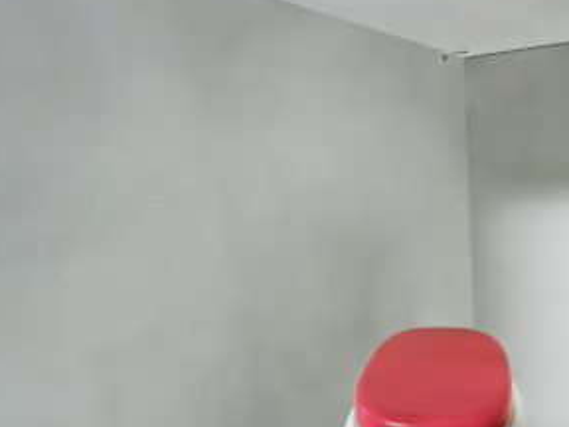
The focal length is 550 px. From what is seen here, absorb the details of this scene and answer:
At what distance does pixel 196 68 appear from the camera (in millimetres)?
149

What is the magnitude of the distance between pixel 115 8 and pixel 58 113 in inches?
1.10

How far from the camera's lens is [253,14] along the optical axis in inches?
6.37

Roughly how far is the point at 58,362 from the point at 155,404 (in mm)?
27

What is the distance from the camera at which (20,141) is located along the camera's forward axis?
0.396ft

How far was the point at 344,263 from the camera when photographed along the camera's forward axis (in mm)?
195

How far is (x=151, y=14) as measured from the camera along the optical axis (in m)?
0.139

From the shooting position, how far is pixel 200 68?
14.9 cm

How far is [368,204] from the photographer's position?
204 millimetres

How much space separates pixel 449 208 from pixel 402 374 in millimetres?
173

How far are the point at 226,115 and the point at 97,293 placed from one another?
2.17 inches

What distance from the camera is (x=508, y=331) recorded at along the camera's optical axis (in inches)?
10.17

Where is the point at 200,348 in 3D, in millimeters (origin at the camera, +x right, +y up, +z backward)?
(-20, -34, -152)

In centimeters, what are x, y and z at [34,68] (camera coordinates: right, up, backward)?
(-4.8, 3.0, -12.2)

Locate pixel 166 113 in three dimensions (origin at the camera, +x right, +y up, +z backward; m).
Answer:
(-0.027, 0.025, -0.143)

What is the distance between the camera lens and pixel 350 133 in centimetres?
19.5

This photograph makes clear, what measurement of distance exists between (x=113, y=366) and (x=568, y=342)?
0.647 feet
